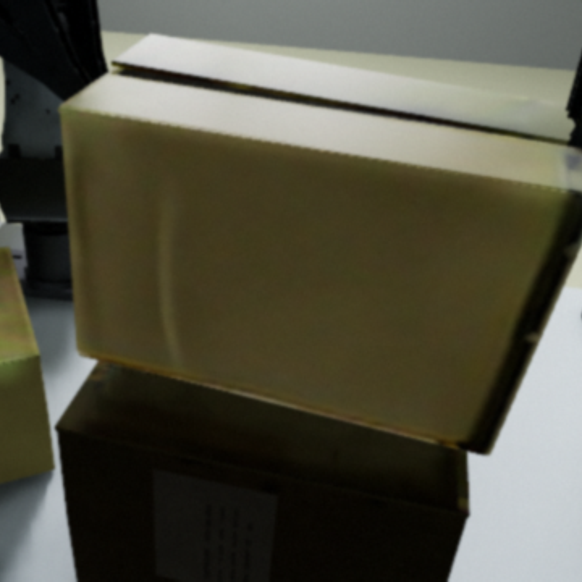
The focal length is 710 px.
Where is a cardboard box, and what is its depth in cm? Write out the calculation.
Pixel: (173, 191)
Opposite edges: (64, 166), (562, 289)
Apparent size = sqrt((562 - 64)^2 + (289 - 166)^2) = 513 px
Physical size: about 20.5 cm
Depth = focal length * physical size / apparent size = 710 * 20.5 / 513 = 28.4 cm
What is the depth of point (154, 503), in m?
0.371
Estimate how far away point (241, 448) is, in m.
0.351
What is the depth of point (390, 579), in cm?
35.8
